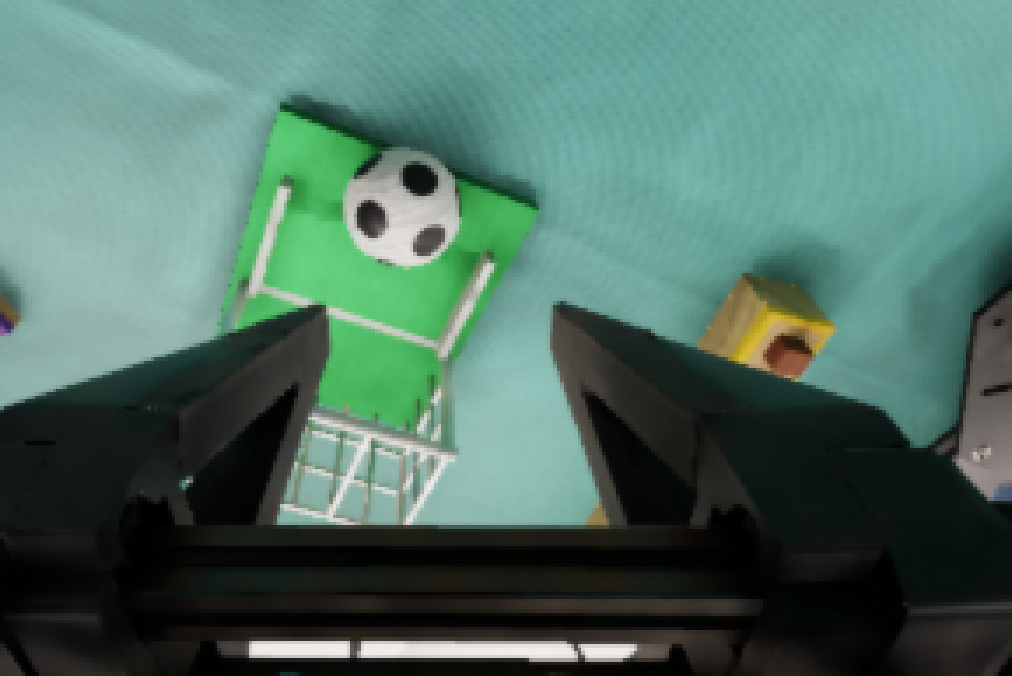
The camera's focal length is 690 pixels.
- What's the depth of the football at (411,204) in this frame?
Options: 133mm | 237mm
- 237mm
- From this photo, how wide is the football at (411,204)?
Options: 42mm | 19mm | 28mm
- 42mm
